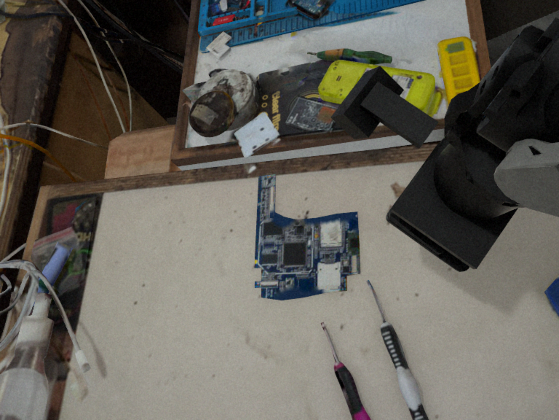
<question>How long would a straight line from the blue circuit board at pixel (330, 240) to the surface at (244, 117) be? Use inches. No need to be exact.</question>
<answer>7</answer>
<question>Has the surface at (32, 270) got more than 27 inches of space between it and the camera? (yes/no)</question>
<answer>no</answer>
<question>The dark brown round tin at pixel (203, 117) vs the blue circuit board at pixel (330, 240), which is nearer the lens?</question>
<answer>blue circuit board</answer>
